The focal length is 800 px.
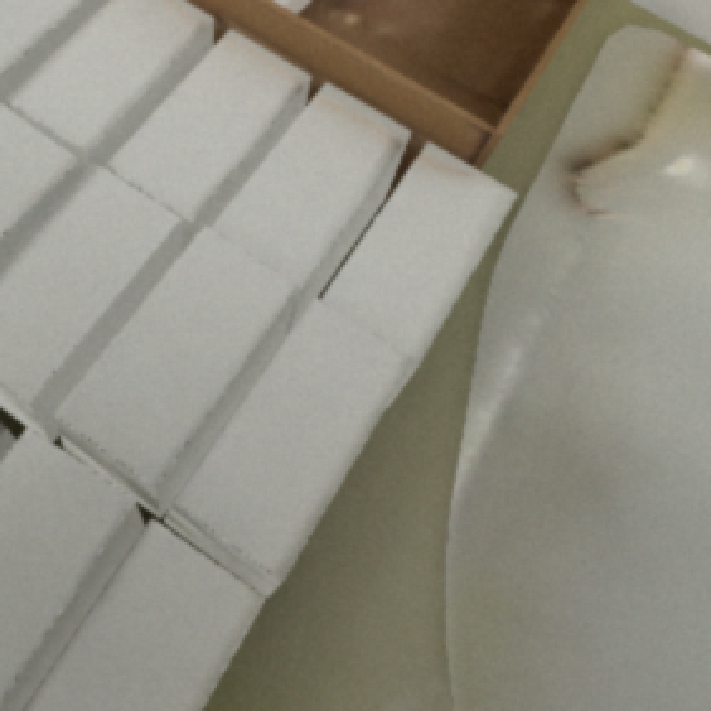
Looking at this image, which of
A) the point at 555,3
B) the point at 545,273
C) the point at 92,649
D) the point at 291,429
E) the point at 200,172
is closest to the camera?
the point at 92,649

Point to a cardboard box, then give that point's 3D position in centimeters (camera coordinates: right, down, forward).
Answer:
[457,61], at (4.5, -12.9, 34.8)

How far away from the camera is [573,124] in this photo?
1.151 ft

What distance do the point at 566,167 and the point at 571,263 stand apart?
0.045 metres

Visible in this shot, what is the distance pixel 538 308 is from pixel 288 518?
14.0 centimetres

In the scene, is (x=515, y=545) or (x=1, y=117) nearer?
(x=1, y=117)

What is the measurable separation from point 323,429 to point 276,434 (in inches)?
0.55

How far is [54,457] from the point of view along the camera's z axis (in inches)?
8.31

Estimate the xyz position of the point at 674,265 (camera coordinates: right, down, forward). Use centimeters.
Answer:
(12.3, -3.7, 33.4)

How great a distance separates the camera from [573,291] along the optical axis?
1.055 ft

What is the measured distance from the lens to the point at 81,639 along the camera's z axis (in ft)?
0.656

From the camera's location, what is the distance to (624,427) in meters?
0.306

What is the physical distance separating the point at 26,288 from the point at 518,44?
0.808 ft

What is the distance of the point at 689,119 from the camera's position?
36.3 cm

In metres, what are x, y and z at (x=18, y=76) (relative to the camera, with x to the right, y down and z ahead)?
(-0.118, -0.098, 0.260)

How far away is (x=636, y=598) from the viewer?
28.6cm

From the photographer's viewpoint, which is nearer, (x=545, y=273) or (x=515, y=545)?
(x=515, y=545)

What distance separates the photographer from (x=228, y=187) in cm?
26.4
